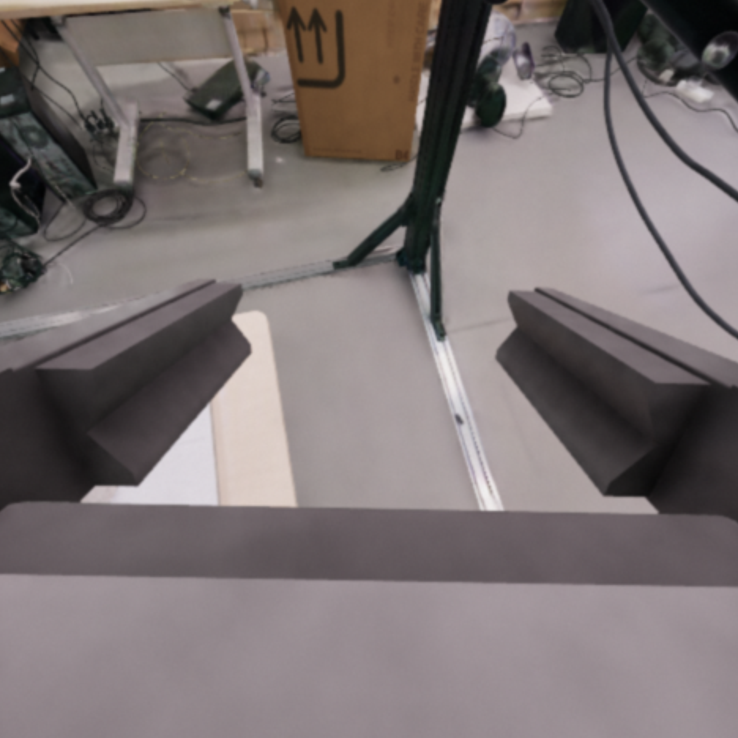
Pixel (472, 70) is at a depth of 77cm.
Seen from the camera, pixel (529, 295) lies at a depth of 9cm.
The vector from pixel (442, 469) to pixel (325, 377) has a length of 52cm.
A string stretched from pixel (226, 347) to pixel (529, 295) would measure 8cm.
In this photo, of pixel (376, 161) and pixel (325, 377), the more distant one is pixel (376, 161).
